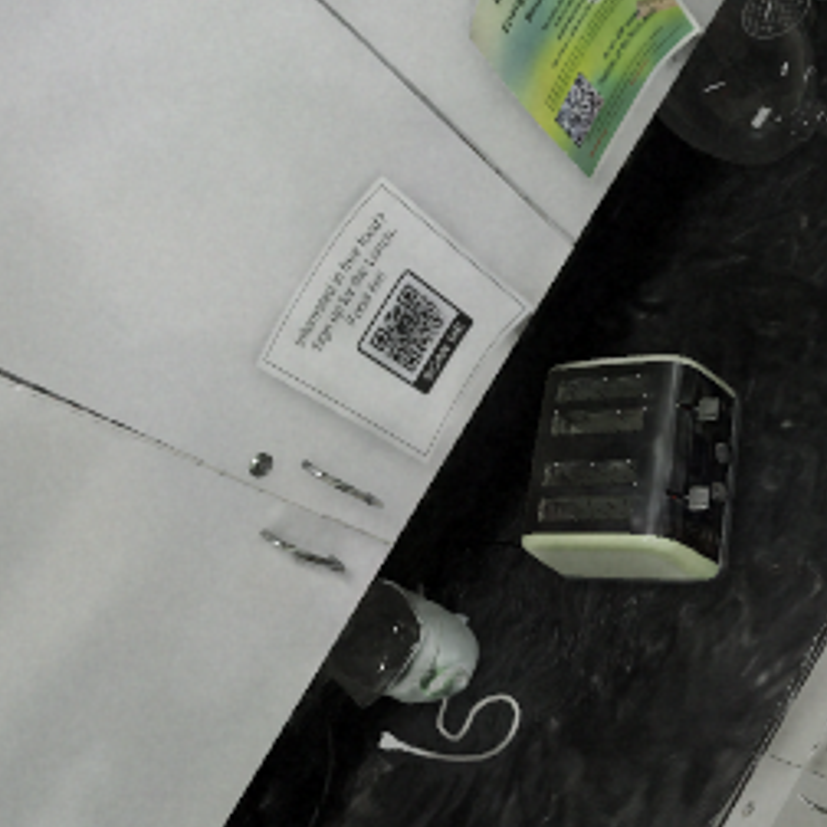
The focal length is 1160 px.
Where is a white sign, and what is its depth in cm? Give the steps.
Pixel: (415, 356)
Endpoints: (338, 409), (453, 240)
Size in the image = √((453 − 338)² + (409 − 240)²) = 204 px
True size ≈ 20.3 cm
Depth = focal length × true size / size in the image = 1160 × 20.3 / 204 = 115.4 cm
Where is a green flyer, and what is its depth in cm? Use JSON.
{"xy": [608, 18], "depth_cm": 120.8}
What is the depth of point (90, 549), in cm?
100.9
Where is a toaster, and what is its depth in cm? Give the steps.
Pixel: (598, 513)
Endpoints: (621, 580), (642, 358)
Size in the image = √((642 − 621)² + (580 − 358)²) = 223 px
True size ≈ 30.5 cm
Depth = focal length × true size / size in the image = 1160 × 30.5 / 223 = 158.7 cm
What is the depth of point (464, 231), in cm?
118.2
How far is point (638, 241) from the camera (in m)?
1.858
